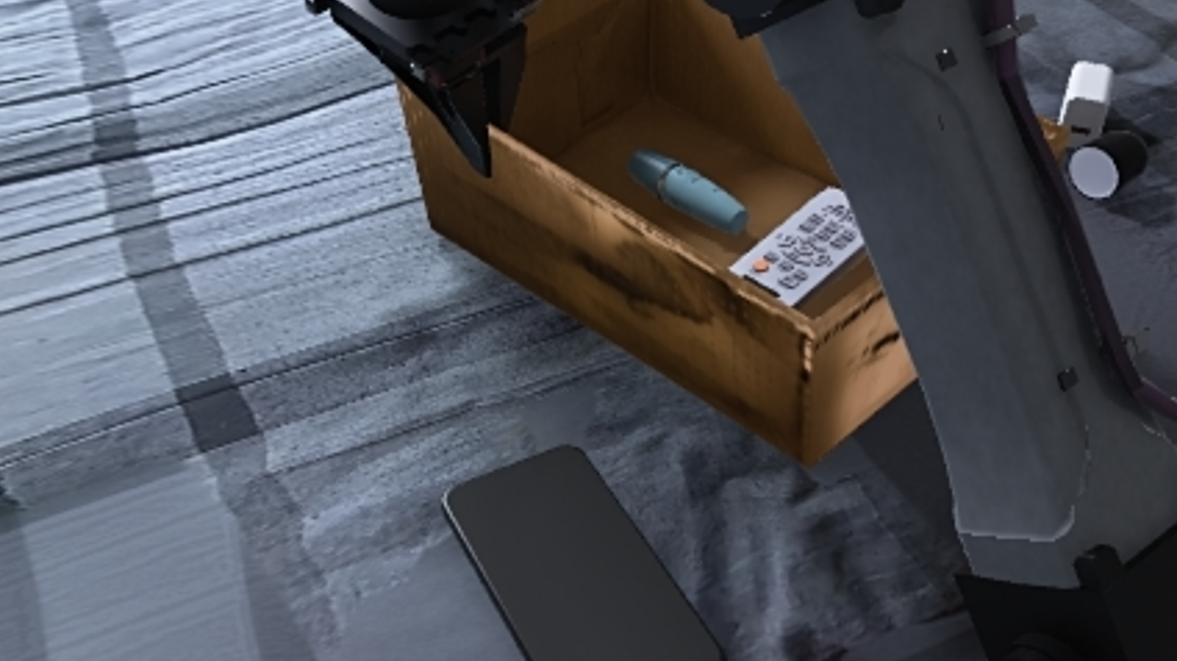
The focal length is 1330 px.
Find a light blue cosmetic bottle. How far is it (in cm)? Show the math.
Pixel: (720, 215)
Edges: (660, 175), (746, 226)
Span in pixels = sqrt((746 - 660)^2 + (226 - 175)^2) = 100 px
Real span ≈ 6.3 cm
Distance from the camera = focal length * real span / span in pixels = 1330 * 6.3 / 100 = 83.8 cm
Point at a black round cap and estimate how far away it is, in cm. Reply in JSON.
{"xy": [1117, 168], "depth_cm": 81.5}
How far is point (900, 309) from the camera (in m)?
0.430
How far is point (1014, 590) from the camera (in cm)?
43.0
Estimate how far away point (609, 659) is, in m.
0.578
